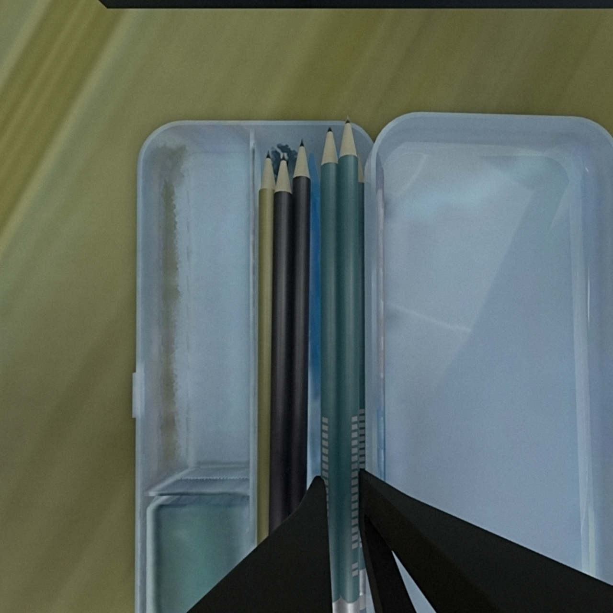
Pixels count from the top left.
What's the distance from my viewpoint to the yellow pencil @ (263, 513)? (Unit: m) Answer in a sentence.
From where the picture was taken, the yellow pencil @ (263, 513) is about 0.095 m away.

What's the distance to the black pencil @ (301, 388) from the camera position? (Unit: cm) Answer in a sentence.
The distance between the lens and the black pencil @ (301, 388) is 9.3 cm.

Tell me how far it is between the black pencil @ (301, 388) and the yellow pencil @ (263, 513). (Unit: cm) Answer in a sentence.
The yellow pencil @ (263, 513) lies at a distance from the black pencil @ (301, 388) of about 4.9 cm.

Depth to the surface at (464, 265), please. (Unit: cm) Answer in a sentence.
The z-distance from the camera to the surface at (464, 265) is 10.2 cm.

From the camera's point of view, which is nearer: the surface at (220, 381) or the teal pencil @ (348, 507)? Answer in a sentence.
The nearer to the camera, of the surface at (220, 381) and the teal pencil @ (348, 507), is the teal pencil @ (348, 507).

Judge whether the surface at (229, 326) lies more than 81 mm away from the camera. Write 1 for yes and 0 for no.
1

